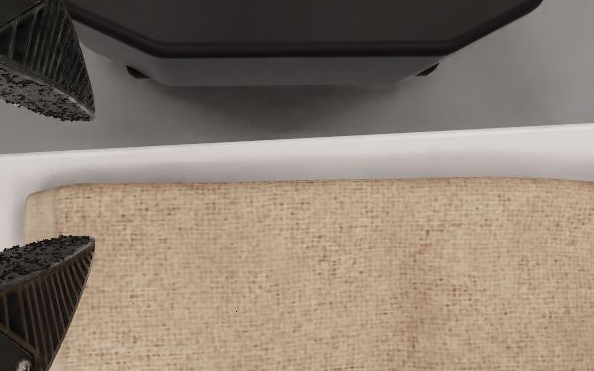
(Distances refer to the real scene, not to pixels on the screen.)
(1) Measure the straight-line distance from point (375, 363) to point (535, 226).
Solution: 0.085 meters
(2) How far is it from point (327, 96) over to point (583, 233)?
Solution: 0.811 meters
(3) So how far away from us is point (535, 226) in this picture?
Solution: 0.258 meters
